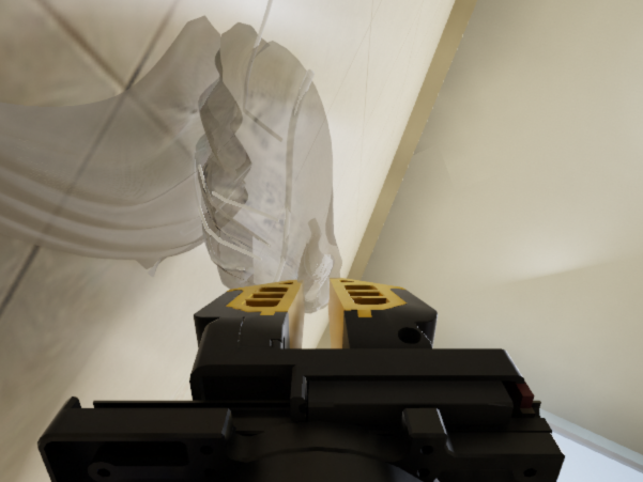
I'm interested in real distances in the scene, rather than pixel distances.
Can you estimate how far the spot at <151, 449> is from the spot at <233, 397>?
0.020 m.
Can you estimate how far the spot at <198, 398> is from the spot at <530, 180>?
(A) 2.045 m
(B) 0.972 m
A
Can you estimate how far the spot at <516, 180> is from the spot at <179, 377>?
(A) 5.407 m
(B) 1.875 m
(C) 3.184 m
B
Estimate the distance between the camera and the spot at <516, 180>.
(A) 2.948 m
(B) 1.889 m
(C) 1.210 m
B
